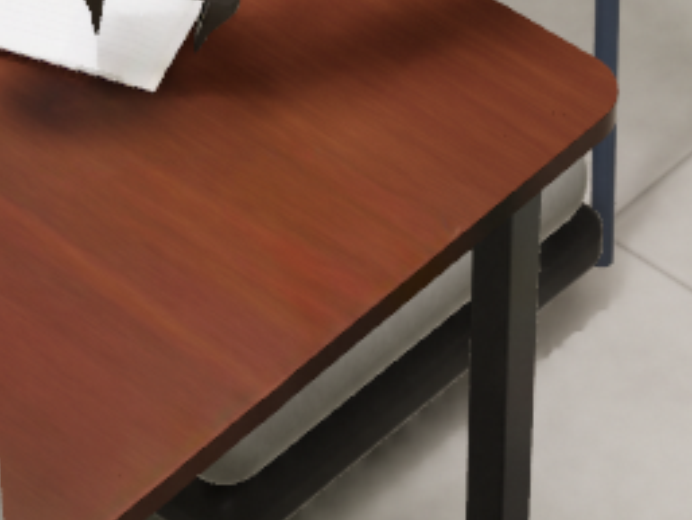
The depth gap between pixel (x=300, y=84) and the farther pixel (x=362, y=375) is 0.61 meters.
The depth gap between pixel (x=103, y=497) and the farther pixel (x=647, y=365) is 1.09 meters.
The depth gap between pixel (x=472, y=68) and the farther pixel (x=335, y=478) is 0.64 meters.
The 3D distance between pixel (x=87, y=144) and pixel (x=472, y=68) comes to 0.27 meters.
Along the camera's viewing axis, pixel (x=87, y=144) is 3.04 meters out.
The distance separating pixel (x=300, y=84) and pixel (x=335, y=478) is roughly 0.72 meters.
